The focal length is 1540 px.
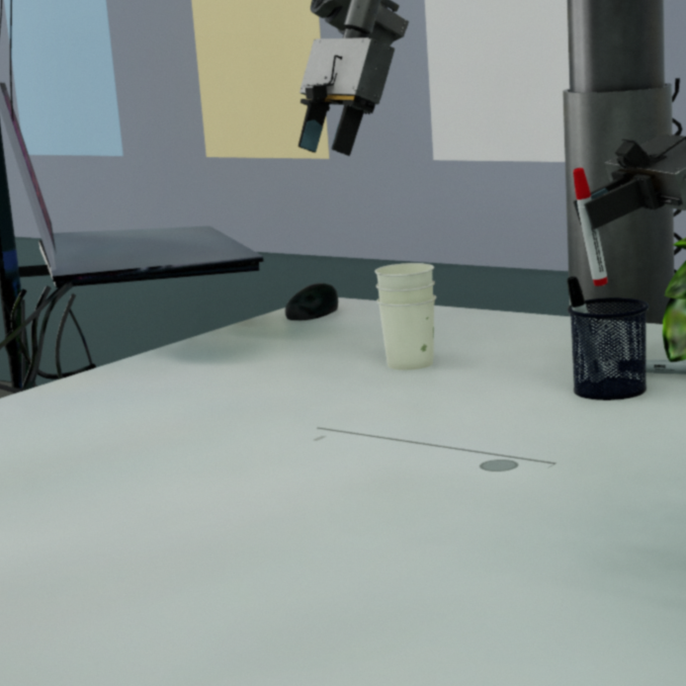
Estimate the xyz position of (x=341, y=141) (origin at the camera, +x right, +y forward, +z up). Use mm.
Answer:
(-2, 2223, 287)

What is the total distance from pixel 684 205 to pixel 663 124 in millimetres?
593

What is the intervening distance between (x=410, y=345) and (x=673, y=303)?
0.781 meters

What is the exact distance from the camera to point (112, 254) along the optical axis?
2.247 metres

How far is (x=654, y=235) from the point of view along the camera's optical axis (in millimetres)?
2247

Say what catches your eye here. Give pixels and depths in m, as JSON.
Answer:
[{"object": "flat grey slab", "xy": [189, 244], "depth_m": 2.289}, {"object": "black mesh pen holder", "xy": [620, 388], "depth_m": 1.733}, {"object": "paper cup", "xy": [405, 343], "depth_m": 1.928}]

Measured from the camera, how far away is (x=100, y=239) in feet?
7.738

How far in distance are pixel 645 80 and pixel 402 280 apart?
21.63 inches

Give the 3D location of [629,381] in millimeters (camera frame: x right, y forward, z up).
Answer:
(322, 1734, -43)

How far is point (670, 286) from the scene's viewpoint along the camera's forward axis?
44.74 inches

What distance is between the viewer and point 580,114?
222.7 cm

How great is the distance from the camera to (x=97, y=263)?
220.2 centimetres

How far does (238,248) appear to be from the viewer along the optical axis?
2.266 meters

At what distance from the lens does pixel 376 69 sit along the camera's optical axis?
7.236 ft
